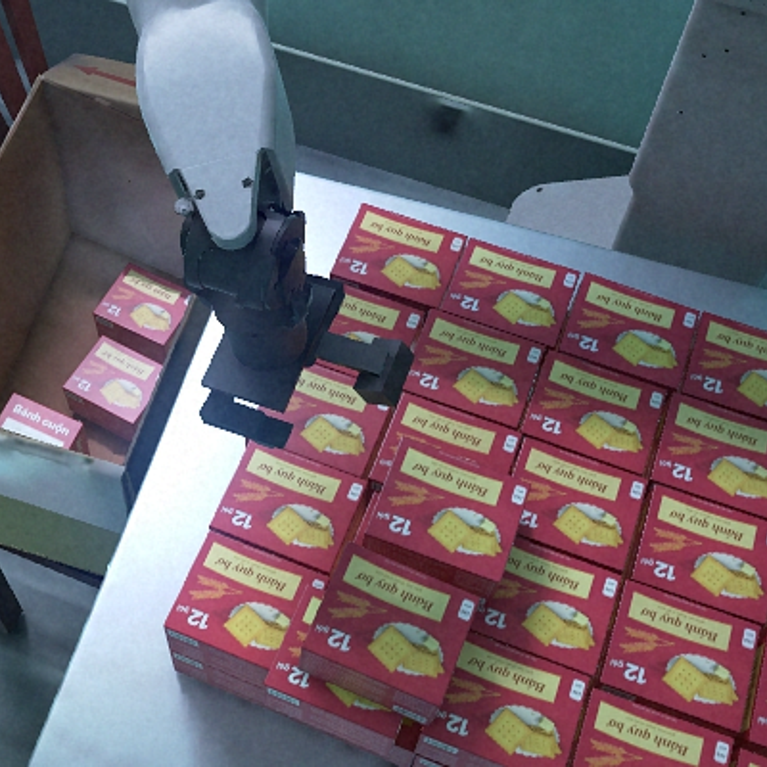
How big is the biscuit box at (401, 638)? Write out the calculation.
Physical span ≈ 10.9 cm
Endpoints: (320, 604), (455, 662)
Span in the image = √((455 - 320)² + (662 - 604)²) = 147 px
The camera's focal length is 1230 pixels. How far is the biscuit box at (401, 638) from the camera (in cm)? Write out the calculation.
Distance = focal length × physical span / span in the image = 1230 × 10.9 / 147 = 91.2 cm
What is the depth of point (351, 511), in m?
1.032
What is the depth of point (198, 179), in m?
0.752
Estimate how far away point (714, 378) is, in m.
1.090
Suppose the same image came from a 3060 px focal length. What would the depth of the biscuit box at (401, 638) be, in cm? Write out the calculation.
Distance = focal length × physical span / span in the image = 3060 × 10.9 / 147 = 226.9 cm
